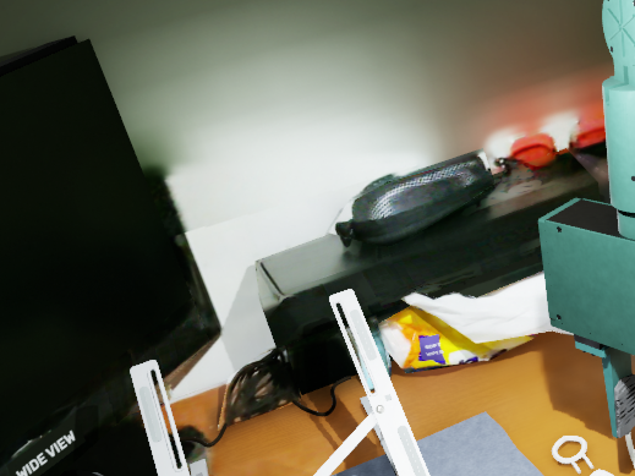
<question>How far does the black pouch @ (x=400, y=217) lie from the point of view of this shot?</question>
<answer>83 cm</answer>
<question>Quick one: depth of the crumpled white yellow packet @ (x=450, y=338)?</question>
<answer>81 cm</answer>
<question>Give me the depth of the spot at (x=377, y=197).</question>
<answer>84 cm</answer>
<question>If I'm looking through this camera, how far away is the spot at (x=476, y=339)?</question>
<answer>77 cm</answer>
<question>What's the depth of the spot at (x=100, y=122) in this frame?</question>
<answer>80 cm</answer>
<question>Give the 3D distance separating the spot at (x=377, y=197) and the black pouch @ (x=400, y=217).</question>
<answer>3 cm</answer>
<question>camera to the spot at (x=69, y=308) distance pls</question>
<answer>78 cm</answer>
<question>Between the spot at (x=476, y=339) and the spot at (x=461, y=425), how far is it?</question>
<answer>8 cm</answer>
